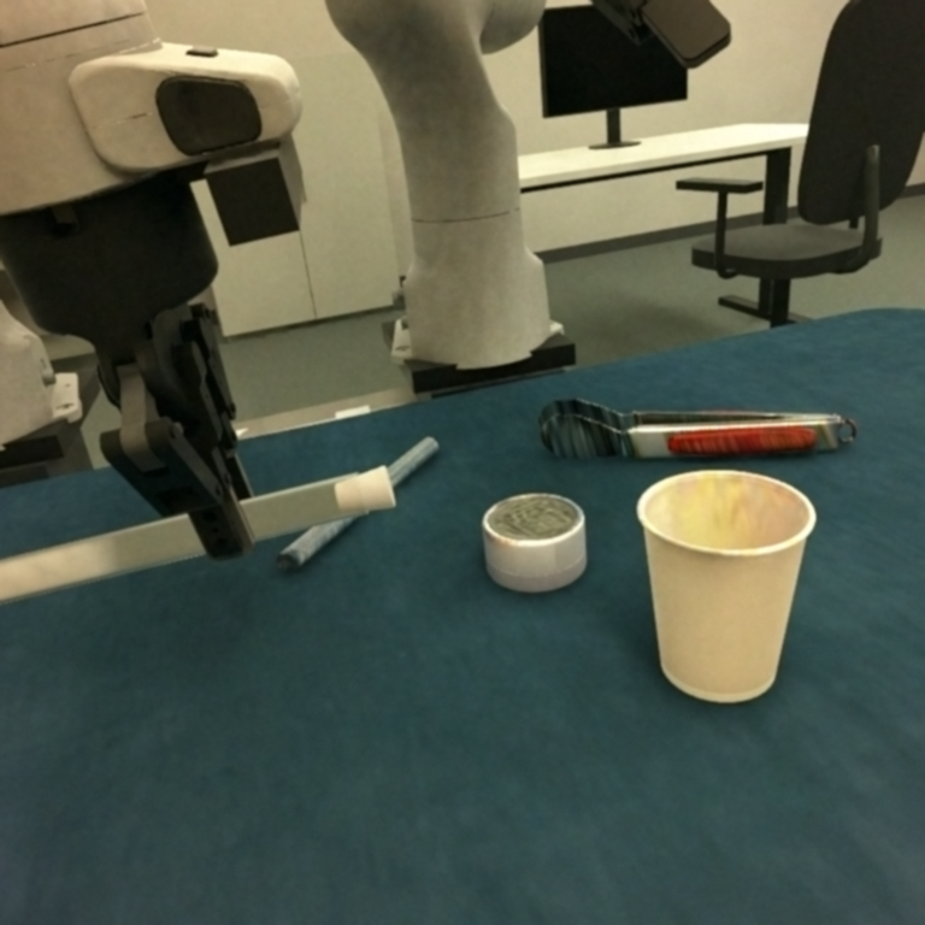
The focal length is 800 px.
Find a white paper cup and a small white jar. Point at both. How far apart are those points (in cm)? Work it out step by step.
White paper cup: pixel (731, 632), depth ≈ 34.5 cm
Small white jar: pixel (548, 524), depth ≈ 46.6 cm
Offset in the image plane ≈ 7.6 cm
Depth offset = 46.6 - 34.5 = 12.1 cm
Straight-line distance = √(offset in the image plane² + depth offset²) = √(7.6² + 12.1²) = 14.3 cm
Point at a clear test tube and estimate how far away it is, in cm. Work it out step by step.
Pixel: (141, 555)
Opposite edges: (92, 537), (103, 579)
Apparent span = √((103 - 92)² + (579 - 537)²) = 43 px
Real span ≈ 2.1 cm
Depth = focal length · real span / apparent span = 800 · 2.1 / 43 = 39.1 cm
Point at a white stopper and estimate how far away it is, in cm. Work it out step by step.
Pixel: (376, 500)
Opposite edges: (371, 471), (381, 509)
Apparent span = √((381 - 371)² + (509 - 471)²) = 39 px
Real span ≈ 1.9 cm
Depth = focal length · real span / apparent span = 800 · 1.9 / 39 = 39.0 cm
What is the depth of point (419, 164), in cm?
73.3
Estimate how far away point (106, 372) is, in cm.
29.8
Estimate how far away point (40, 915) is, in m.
0.305
